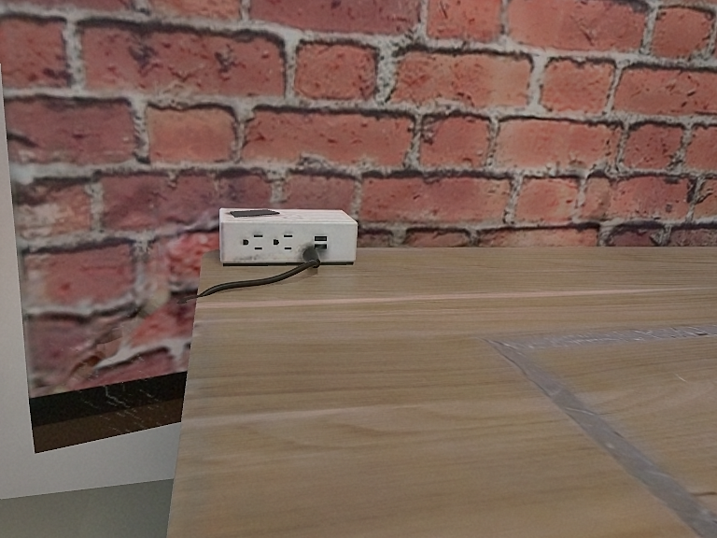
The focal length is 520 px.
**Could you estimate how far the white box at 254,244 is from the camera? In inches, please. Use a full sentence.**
The estimated depth of the white box at 254,244 from the camera is 20.3 in.

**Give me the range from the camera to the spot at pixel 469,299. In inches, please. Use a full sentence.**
The distance from the camera to the spot at pixel 469,299 is 18.6 in.

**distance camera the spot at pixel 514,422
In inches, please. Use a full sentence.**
Seen from the camera, the spot at pixel 514,422 lies at a depth of 11.2 in.

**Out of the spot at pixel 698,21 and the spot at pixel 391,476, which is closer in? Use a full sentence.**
Out of the spot at pixel 698,21 and the spot at pixel 391,476, closest to the camera is the spot at pixel 391,476.

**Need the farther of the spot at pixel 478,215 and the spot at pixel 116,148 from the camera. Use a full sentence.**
Comparing how far the spot at pixel 478,215 and the spot at pixel 116,148 are from the camera, the farther is the spot at pixel 478,215.

